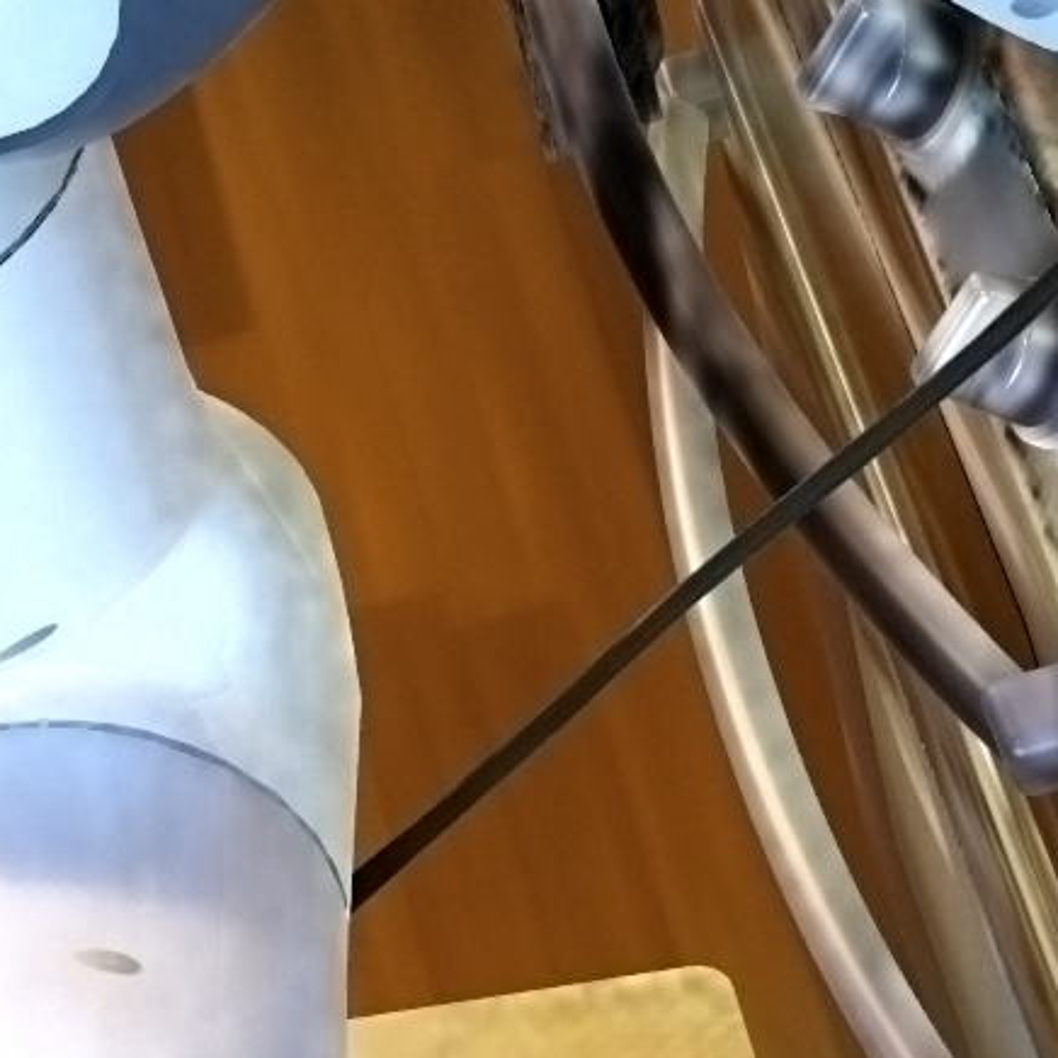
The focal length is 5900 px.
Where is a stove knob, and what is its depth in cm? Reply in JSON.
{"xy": [891, 52], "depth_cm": 172.3}
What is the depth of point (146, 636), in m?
1.108
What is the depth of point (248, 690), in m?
1.124
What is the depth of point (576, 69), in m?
1.904
